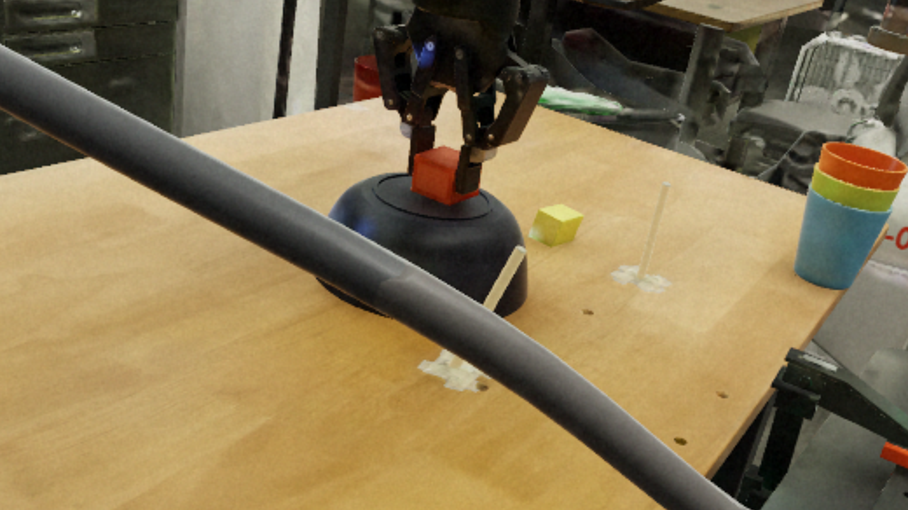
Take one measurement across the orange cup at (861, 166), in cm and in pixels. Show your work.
Actual size ≈ 7.4 cm
Edges: (821, 156), (904, 177)
Size in pixels = √((904 - 821)² + (177 - 156)²) = 86 px
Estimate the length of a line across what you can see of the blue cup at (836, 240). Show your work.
Actual size ≈ 6.5 cm
Edges: (799, 231), (871, 250)
Size in pixels = √((871 - 799)² + (250 - 231)²) = 74 px
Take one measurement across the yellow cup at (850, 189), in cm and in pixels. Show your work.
Actual size ≈ 7.3 cm
Edges: (812, 178), (892, 202)
Size in pixels = √((892 - 812)² + (202 - 178)²) = 84 px
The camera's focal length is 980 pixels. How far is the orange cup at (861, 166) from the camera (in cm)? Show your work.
Depth = focal length · actual size / size in pixels = 980 · 7.4 / 86 = 84.3 cm
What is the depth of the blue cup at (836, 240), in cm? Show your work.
Depth = focal length · actual size / size in pixels = 980 · 6.5 / 74 = 86.1 cm
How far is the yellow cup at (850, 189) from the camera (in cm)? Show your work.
Depth = focal length · actual size / size in pixels = 980 · 7.3 / 84 = 85.2 cm
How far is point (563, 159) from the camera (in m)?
1.11
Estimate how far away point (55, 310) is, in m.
0.61
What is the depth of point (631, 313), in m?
0.78
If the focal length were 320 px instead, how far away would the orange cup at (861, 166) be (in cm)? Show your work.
Depth = focal length · actual size / size in pixels = 320 · 7.4 / 86 = 27.5 cm
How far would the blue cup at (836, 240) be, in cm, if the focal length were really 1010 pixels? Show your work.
Depth = focal length · actual size / size in pixels = 1010 · 6.5 / 74 = 88.7 cm
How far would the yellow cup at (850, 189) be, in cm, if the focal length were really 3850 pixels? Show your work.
Depth = focal length · actual size / size in pixels = 3850 · 7.3 / 84 = 334.6 cm
